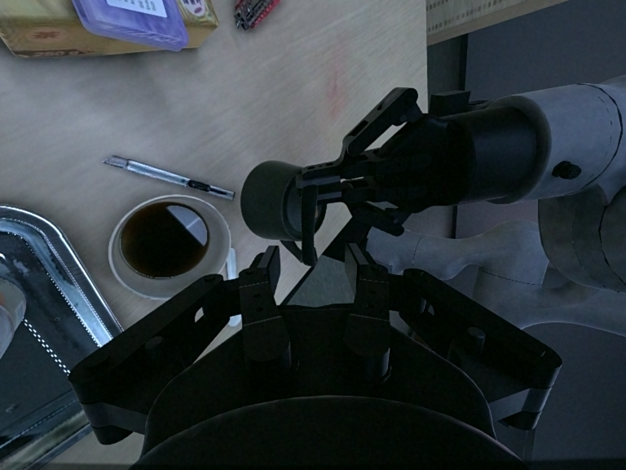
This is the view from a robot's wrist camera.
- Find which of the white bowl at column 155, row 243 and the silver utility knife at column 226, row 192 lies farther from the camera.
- The silver utility knife
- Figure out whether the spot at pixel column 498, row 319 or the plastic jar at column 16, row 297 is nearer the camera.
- The spot at pixel column 498, row 319
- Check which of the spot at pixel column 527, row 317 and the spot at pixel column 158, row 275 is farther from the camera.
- The spot at pixel column 527, row 317
